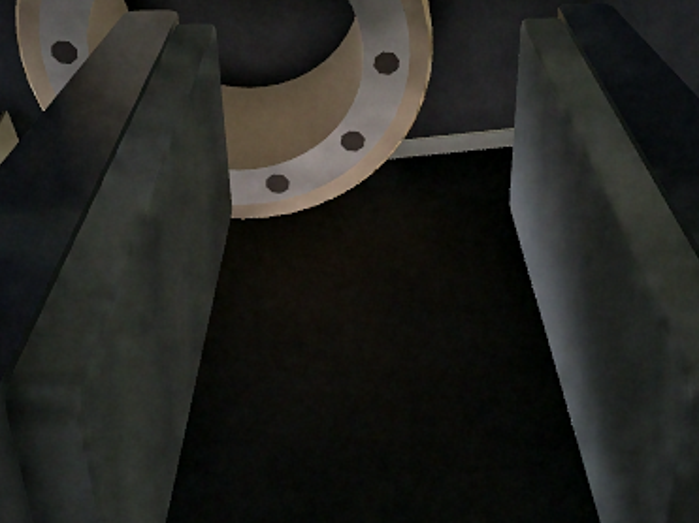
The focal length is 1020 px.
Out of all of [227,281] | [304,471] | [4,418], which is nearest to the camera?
[4,418]

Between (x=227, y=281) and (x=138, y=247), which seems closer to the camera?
(x=138, y=247)

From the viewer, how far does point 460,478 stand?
0.091m

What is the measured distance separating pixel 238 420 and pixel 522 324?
1.20 inches

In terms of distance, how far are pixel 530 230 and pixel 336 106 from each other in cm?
3.7

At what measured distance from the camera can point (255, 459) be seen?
0.095 meters

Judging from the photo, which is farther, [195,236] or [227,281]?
[227,281]

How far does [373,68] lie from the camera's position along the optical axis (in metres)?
0.102

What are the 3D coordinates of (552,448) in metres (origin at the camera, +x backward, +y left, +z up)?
(-0.092, -0.018, -0.017)

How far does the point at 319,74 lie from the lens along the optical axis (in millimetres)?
120

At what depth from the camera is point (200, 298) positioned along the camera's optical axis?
72 millimetres

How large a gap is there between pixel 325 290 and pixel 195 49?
4.2 cm

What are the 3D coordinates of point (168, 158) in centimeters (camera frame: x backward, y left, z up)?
(-6.1, 1.1, 0.6)

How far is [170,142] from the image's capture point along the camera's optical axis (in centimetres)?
6.2

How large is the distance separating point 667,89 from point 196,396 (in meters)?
0.057

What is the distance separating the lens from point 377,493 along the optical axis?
9.0 centimetres

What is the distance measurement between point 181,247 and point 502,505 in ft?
0.130

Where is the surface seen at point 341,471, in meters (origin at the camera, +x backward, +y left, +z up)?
(-0.093, 0.001, -0.019)

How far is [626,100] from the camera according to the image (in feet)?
0.212

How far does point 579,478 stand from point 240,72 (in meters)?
0.064

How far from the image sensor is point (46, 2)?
0.098 metres

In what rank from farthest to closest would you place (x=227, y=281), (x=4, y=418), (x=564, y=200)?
(x=227, y=281), (x=564, y=200), (x=4, y=418)

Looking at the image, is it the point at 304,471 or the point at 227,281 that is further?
the point at 227,281
